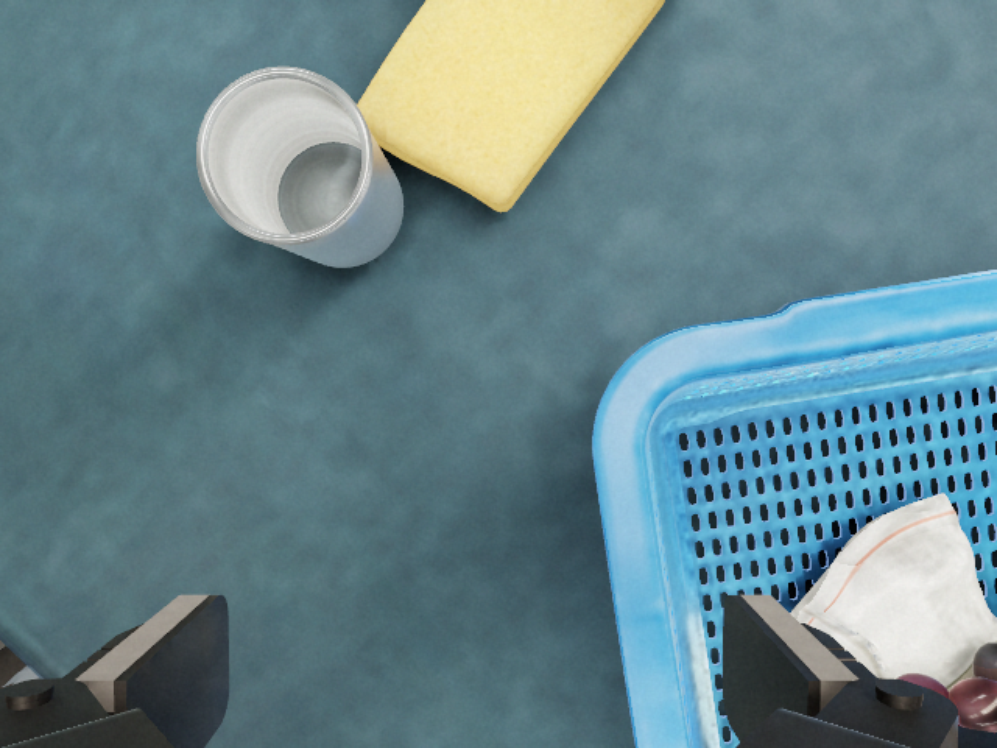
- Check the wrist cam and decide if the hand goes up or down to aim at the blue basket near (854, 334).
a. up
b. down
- a. up
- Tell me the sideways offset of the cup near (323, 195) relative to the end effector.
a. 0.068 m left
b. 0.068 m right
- a. 0.068 m left
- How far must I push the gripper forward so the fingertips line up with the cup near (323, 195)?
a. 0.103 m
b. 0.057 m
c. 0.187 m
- c. 0.187 m
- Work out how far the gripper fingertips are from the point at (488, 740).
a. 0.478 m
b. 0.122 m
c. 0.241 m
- c. 0.241 m
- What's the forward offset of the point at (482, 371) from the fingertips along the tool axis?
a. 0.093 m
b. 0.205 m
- b. 0.205 m
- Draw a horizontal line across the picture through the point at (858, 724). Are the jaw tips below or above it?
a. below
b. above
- b. above
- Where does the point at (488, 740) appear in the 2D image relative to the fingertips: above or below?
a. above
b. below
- b. below
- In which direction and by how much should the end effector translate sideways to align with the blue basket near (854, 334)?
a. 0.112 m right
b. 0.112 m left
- a. 0.112 m right
